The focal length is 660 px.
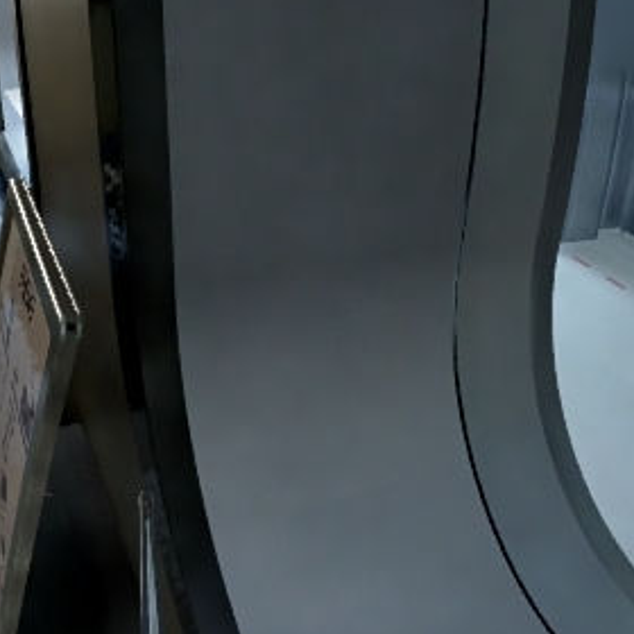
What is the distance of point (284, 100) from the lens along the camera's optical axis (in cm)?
26.7

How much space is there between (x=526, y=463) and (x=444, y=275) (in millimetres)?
126

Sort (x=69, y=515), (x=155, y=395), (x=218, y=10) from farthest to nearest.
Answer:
(x=69, y=515), (x=155, y=395), (x=218, y=10)

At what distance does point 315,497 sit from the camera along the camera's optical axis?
1.064ft

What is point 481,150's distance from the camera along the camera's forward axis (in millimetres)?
330

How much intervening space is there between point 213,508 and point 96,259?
6.35 inches

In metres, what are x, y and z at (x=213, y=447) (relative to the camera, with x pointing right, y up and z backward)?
(-0.048, -0.061, -0.306)

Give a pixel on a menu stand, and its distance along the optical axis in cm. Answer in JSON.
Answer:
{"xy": [16, 592], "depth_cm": 28.0}

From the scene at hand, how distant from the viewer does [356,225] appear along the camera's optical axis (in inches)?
12.32

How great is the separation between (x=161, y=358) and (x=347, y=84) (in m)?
0.146

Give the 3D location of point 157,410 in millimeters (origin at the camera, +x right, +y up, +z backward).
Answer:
(-72, -42, -291)

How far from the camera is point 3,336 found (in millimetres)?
382

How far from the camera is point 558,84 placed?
0.338m

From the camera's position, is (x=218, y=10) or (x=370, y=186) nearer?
(x=218, y=10)

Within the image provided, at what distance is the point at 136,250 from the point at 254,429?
10.6 cm

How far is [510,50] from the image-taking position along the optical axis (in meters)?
0.312

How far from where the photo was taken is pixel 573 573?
0.350 metres
